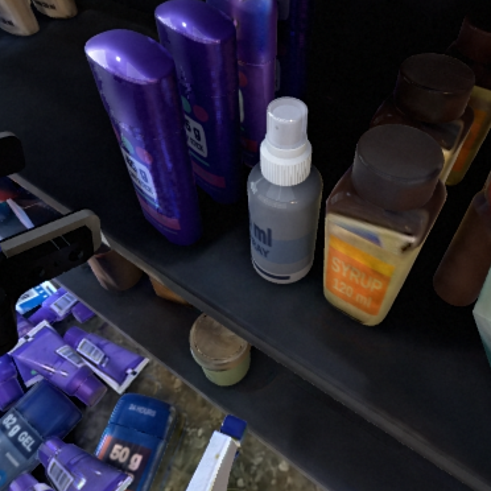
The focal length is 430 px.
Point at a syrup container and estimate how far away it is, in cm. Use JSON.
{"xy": [368, 261], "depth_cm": 19.1}
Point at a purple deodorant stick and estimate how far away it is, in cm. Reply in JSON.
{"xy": [169, 214], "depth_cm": 25.4}
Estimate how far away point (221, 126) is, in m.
0.248
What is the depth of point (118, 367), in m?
0.458
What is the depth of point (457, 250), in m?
0.221
